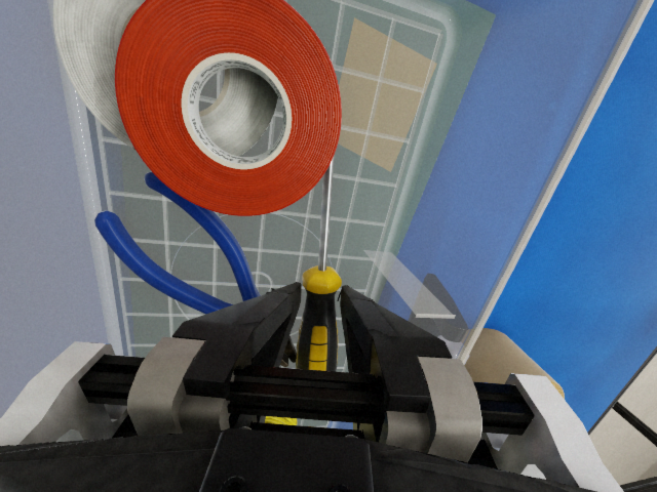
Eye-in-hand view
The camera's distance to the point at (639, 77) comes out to 16.0 cm.
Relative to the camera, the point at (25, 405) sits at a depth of 7.0 cm.
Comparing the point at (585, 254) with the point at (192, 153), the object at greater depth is the point at (585, 254).
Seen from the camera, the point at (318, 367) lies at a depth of 16.6 cm.
